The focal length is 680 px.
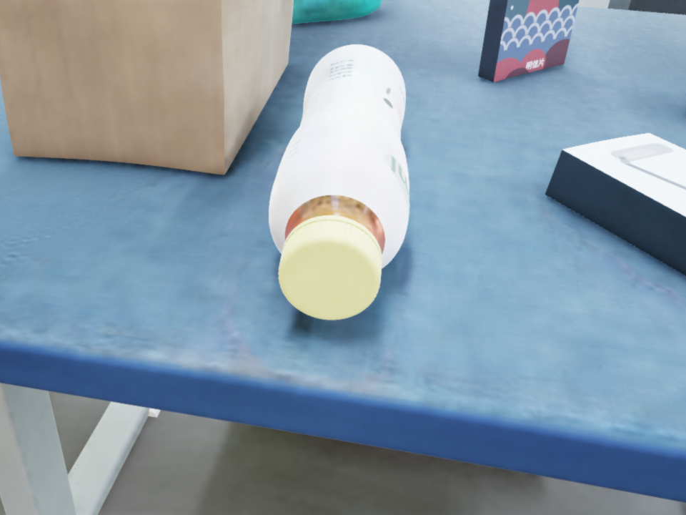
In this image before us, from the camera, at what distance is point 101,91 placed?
0.37 metres

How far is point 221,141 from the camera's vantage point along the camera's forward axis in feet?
1.25

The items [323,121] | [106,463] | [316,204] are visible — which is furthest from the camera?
[106,463]

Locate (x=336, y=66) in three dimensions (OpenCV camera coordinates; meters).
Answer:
(-0.004, -0.109, 0.388)

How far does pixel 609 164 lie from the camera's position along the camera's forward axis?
14.42 inches

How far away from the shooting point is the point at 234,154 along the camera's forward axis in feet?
1.35

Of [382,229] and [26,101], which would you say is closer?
[382,229]

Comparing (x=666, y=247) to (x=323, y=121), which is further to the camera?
(x=666, y=247)

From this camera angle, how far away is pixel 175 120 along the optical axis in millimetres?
376

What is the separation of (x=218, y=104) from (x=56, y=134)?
0.10 meters

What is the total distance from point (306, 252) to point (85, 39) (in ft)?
0.65

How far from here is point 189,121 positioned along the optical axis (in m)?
0.38

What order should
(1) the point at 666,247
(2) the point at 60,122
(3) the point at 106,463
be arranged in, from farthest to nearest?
(3) the point at 106,463 > (2) the point at 60,122 > (1) the point at 666,247

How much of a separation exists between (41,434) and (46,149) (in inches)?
22.68

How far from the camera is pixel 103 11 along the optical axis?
34.6 centimetres

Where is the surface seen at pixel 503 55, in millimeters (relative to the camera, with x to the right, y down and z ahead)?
(128, -161, 552)

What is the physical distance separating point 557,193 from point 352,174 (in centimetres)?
16.2

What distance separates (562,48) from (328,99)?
1.097 feet

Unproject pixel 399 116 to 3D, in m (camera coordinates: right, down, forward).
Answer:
(0.031, -0.077, 0.378)

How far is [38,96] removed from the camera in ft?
1.23

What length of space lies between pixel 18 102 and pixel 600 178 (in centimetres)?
32.0

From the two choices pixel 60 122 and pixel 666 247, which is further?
pixel 60 122

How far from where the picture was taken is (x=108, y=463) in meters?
1.09
